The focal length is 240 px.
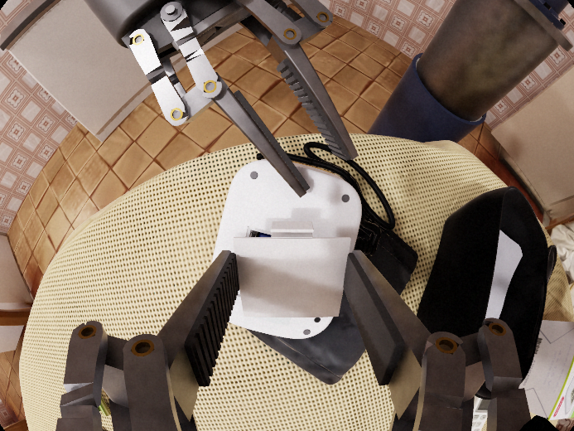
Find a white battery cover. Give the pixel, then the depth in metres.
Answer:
(296, 289), 0.121 metres

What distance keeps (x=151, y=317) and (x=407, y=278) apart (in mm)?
243

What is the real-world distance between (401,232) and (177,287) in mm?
221

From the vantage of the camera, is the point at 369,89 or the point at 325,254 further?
the point at 369,89

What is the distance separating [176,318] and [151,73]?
0.101m

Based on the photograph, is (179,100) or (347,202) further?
(347,202)

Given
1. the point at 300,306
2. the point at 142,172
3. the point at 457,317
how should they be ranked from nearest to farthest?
the point at 300,306 < the point at 457,317 < the point at 142,172

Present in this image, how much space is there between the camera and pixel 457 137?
1.195 ft

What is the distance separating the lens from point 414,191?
0.236 meters

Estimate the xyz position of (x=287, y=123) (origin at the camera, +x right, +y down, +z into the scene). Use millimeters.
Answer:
(0, -466, 1173)

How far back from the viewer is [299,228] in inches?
4.22

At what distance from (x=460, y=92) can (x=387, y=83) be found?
1.254 m

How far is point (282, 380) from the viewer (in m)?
0.187

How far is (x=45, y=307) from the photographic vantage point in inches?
7.05

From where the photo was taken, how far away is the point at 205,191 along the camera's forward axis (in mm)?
224

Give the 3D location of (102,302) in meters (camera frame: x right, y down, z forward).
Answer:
(-0.191, 0.089, 0.191)

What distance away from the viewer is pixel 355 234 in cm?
16.0

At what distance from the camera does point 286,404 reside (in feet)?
0.593

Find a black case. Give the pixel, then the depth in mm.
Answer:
[461,245], 178 mm
